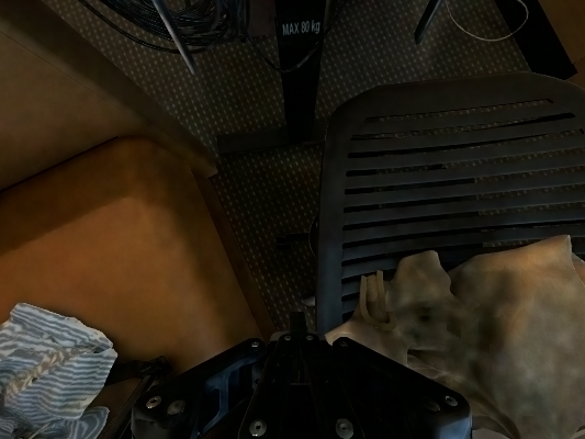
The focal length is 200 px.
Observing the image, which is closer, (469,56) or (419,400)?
(419,400)

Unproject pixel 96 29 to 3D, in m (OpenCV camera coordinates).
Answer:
(-0.733, -0.712, 0.764)

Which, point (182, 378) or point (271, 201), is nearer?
point (182, 378)

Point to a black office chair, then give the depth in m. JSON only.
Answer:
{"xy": [446, 211], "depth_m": 0.312}

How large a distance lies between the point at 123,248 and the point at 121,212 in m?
0.056

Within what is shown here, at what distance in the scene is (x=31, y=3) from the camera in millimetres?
219

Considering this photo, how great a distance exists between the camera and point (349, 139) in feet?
0.945

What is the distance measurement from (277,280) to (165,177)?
0.478m

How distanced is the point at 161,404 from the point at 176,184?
384 mm

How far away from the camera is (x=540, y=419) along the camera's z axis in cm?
20.5

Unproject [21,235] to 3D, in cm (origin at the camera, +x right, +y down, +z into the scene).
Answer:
(-42.7, 2.5, 32.4)

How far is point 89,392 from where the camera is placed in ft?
0.851

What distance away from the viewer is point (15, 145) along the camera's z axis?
11.22 inches

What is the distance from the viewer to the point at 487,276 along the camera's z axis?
260 mm

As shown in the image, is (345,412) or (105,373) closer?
(345,412)

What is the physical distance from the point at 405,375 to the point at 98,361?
36.9cm

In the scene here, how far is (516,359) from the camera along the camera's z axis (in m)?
0.206

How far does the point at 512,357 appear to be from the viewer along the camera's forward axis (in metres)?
0.207
